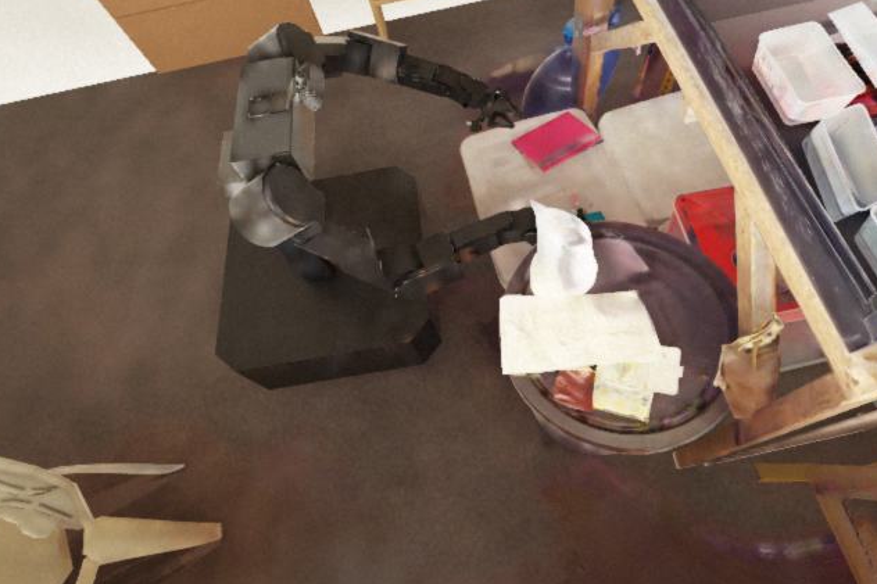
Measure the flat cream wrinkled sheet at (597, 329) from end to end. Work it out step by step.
True size ≈ 29.4 cm
Edge pixels: (500, 335), (653, 326)
Size in pixels = √((653 - 500)² + (335 - 326)²) = 153 px
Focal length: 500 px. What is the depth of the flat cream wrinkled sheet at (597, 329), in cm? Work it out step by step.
Distance = focal length × true size / size in pixels = 500 × 29.4 / 153 = 96.1 cm
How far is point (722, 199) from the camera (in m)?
1.204
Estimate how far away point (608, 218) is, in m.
1.358
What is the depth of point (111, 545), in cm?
109.7
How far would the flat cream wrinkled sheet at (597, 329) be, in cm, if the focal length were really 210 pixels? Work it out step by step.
Distance = focal length × true size / size in pixels = 210 × 29.4 / 153 = 40.4 cm
